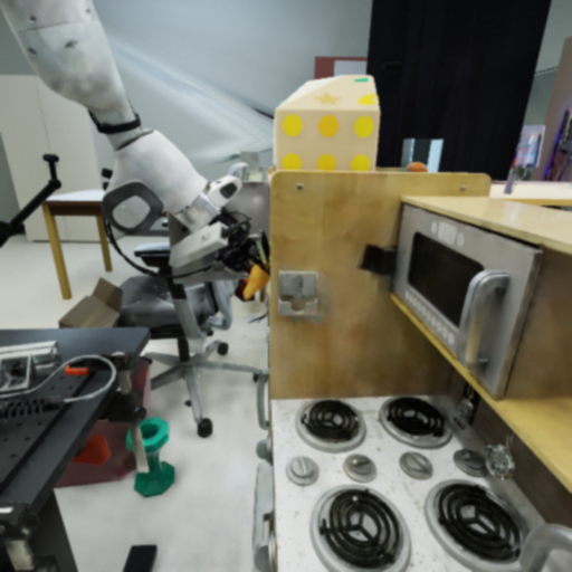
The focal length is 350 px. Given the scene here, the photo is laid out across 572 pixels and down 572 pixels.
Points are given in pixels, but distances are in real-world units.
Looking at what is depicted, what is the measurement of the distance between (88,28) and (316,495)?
72.9 centimetres

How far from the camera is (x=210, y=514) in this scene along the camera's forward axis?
107.9 cm

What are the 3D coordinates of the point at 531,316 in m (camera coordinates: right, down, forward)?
(0.237, 0.030, 0.335)

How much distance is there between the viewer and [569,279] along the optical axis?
323 millimetres

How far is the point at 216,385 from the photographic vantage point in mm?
1679

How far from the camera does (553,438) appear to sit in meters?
0.315

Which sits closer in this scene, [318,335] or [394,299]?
[394,299]

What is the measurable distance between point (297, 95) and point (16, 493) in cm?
68.0

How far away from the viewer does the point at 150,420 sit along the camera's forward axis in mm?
1161

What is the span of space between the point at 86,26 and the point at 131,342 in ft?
1.644

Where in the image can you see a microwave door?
(449, 274)

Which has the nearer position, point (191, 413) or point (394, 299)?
point (394, 299)

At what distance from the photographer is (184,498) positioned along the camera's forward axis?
1126 mm

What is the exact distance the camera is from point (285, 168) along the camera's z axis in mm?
610

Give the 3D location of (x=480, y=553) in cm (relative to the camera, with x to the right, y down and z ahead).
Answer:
(24.7, 33.9, 43.8)

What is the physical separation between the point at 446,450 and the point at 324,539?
280mm

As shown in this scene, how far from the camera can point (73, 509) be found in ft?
3.560

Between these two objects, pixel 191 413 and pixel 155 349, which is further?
pixel 155 349
